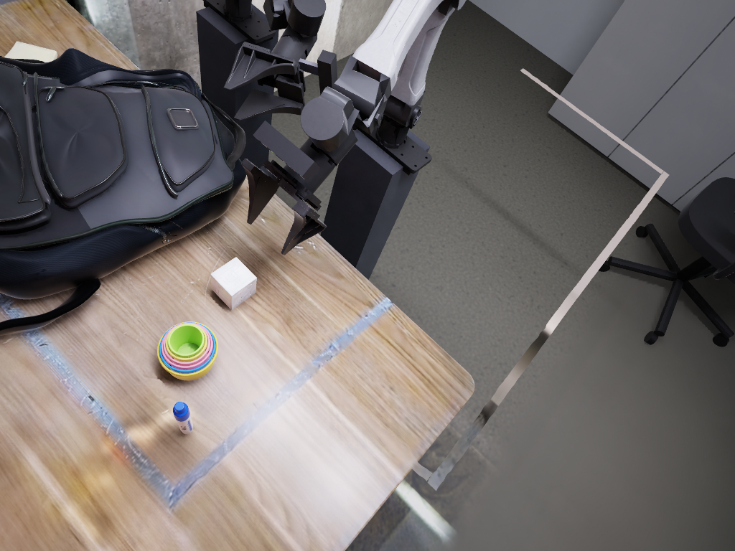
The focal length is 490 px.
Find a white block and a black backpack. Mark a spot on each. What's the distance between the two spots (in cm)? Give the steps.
White block: at (234, 283), depth ≈ 79.4 cm
Black backpack: at (65, 158), depth ≈ 74.1 cm
Offset across the image ≈ 30.4 cm
Depth offset = 79.4 - 74.1 = 5.3 cm
Total distance = sqrt(offset across the image^2 + depth offset^2) = sqrt(30.4^2 + 5.3^2) = 30.9 cm
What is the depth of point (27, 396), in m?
0.693
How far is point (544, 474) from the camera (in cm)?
171.2
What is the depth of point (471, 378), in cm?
86.4
